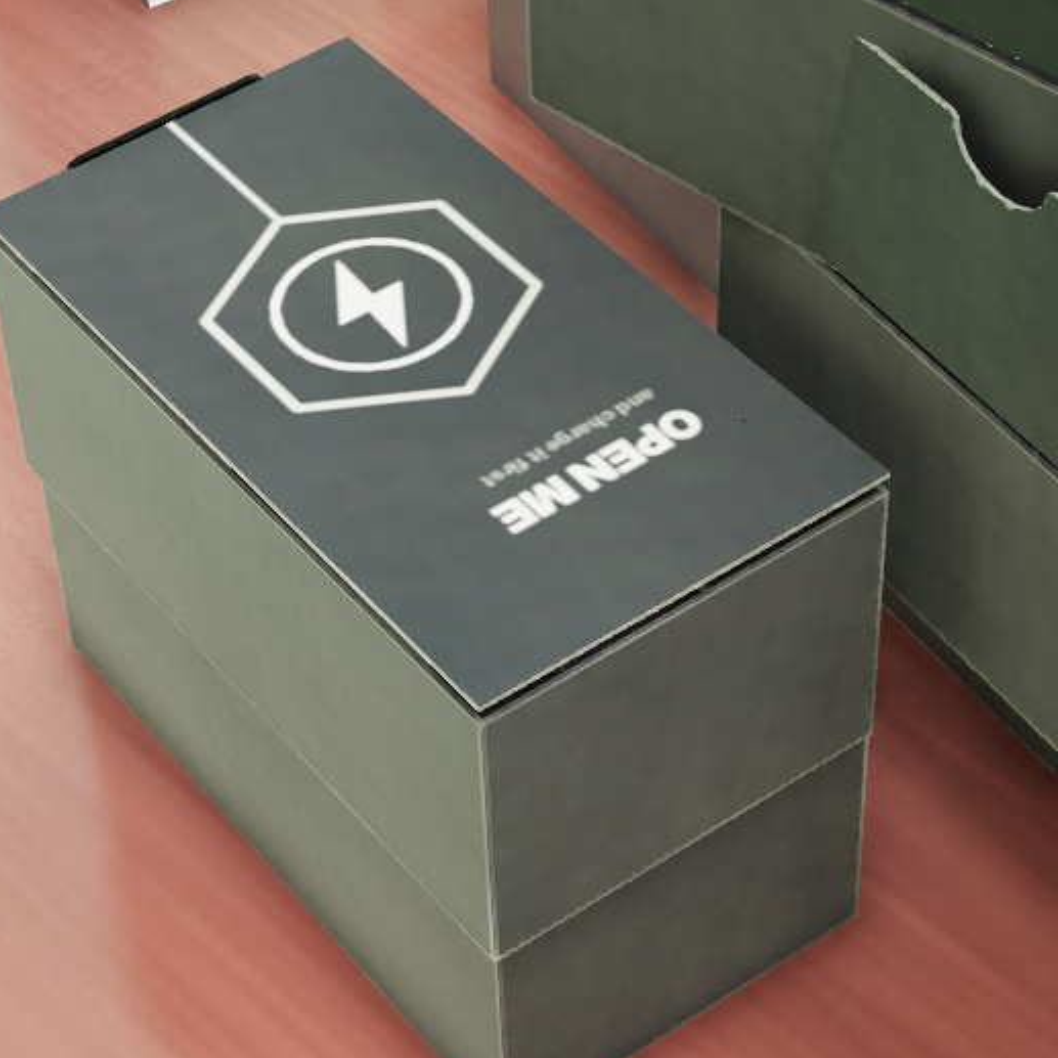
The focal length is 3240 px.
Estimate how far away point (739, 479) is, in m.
0.598
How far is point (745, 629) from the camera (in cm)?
59.8
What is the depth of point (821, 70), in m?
0.614
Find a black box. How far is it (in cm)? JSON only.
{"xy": [365, 547], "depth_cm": 59.4}
